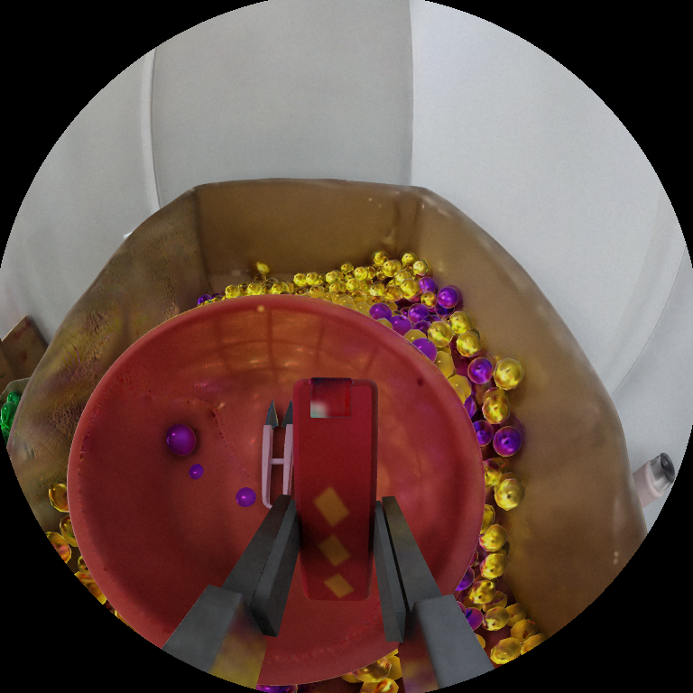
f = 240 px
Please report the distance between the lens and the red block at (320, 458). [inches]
Approx. 2.3 in.
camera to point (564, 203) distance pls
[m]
Approx. 0.137 m.
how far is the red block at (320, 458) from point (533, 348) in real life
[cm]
Approx. 23.3 cm.
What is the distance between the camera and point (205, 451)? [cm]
Approx. 18.3 cm.
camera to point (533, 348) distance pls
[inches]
Approx. 7.5 in.
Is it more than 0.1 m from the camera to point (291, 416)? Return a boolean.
True
